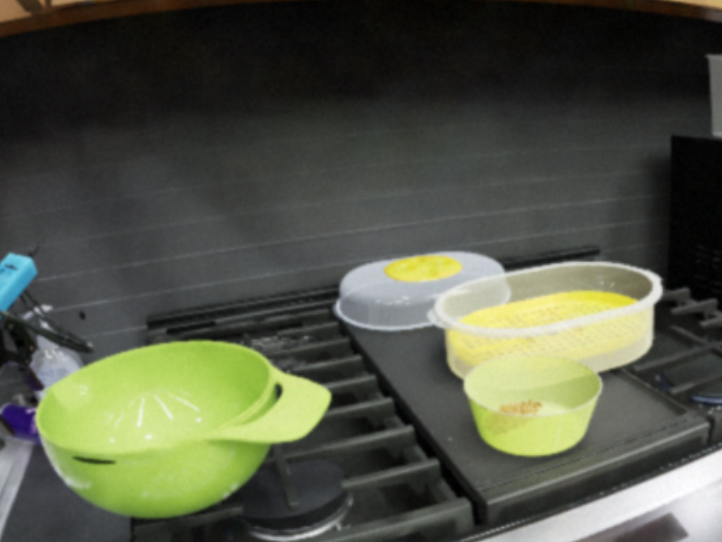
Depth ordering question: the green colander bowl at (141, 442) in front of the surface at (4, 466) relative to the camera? Yes.
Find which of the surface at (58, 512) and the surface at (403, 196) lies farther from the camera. The surface at (403, 196).
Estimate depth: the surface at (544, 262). 994 millimetres.
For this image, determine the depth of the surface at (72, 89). 781 millimetres.
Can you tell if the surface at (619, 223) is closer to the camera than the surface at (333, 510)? No.
